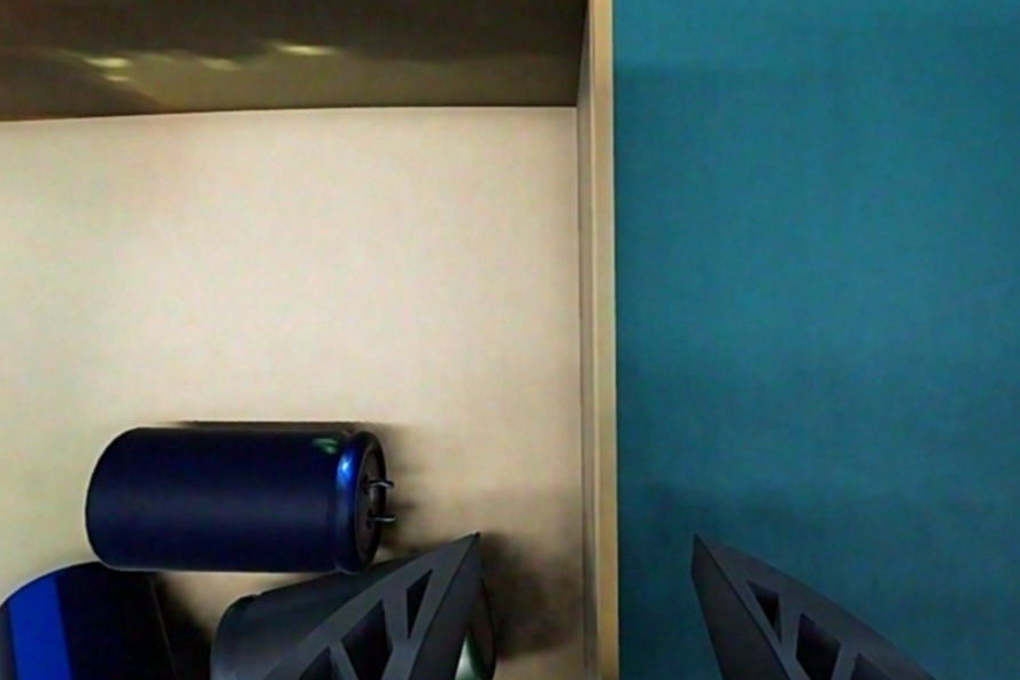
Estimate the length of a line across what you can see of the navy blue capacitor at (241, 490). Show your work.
Real size ≈ 3.4 cm
Endpoints: (240, 571), (242, 428)
Size in the image = √((242 - 240)² + (571 - 428)²) = 143 px
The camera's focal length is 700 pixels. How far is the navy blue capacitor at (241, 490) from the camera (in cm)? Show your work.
Distance = focal length · real size / size in the image = 700 · 3.4 / 143 = 16.6 cm
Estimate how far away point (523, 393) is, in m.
0.19
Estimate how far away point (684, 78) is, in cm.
19.9
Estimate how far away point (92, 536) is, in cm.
16.2
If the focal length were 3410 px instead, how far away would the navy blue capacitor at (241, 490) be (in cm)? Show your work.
Distance = focal length · real size / size in the image = 3410 · 3.4 / 143 = 81.1 cm
